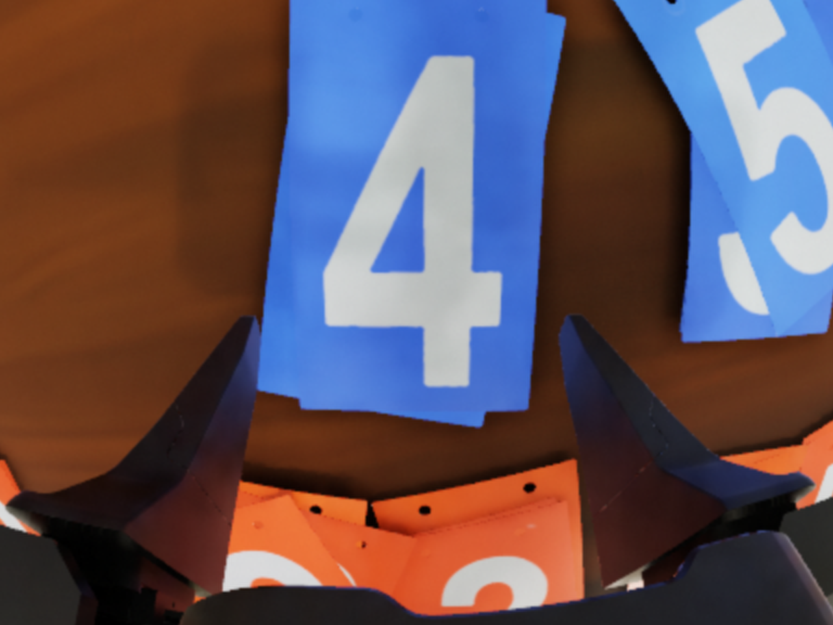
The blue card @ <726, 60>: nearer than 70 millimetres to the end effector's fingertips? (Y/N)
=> N
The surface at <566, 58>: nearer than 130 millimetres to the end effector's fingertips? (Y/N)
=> Y
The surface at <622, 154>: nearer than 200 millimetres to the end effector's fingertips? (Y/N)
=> Y
